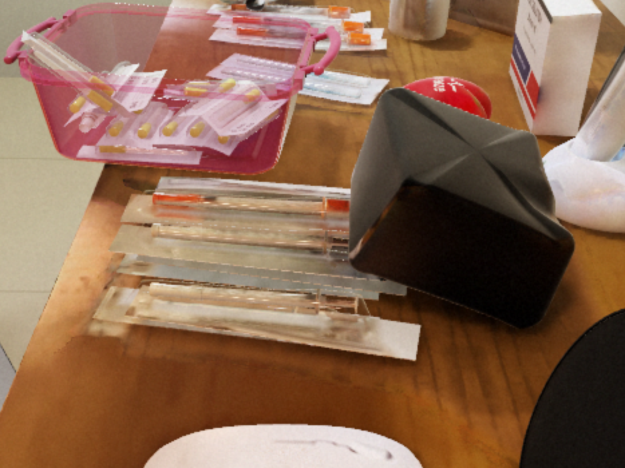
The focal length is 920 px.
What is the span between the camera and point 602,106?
557mm

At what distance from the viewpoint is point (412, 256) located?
0.443 meters

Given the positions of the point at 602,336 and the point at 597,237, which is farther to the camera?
the point at 597,237

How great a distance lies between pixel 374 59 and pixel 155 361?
1.432 feet

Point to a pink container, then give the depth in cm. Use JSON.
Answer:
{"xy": [129, 106], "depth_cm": 58.3}

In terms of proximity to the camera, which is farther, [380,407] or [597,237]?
[597,237]

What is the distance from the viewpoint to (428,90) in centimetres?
63.4

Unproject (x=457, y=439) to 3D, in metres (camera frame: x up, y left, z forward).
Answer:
(-0.092, -0.064, 0.409)

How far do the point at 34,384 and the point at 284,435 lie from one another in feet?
0.444

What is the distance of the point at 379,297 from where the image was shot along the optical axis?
499mm

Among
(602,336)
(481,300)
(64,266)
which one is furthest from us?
(64,266)

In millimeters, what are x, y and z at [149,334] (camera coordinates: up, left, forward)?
(-51, 82, 465)

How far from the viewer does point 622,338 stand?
1.176 ft

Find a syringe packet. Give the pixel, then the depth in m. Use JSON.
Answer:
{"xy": [297, 320], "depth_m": 0.460}

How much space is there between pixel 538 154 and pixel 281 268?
0.566ft

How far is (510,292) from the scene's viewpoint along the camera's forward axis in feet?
1.475

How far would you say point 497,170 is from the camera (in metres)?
0.481

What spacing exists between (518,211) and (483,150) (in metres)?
0.067

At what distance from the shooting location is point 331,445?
1.189 feet
